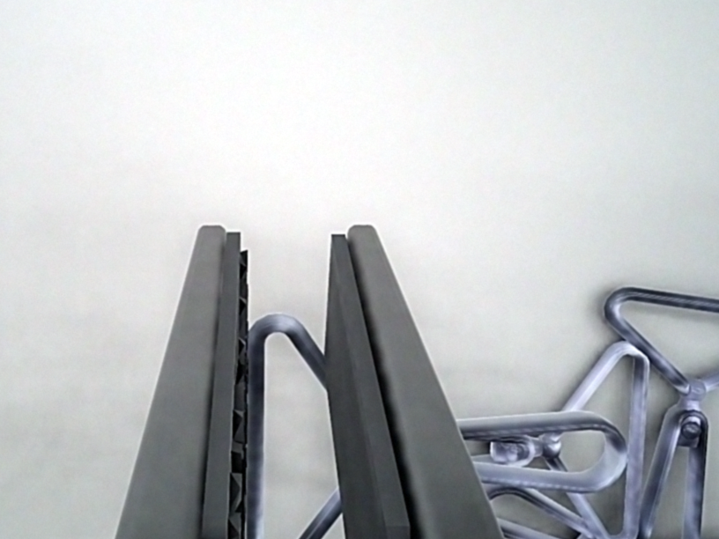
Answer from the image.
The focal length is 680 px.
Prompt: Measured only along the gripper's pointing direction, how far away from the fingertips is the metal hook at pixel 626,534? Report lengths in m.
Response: 0.015 m

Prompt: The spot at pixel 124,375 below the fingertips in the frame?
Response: yes

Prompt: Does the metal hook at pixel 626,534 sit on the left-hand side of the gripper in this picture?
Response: no

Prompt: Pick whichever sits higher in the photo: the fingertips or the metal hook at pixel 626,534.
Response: the fingertips

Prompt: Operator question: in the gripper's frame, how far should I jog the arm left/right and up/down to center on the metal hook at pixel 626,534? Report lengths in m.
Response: right by 0.079 m and down by 0.075 m

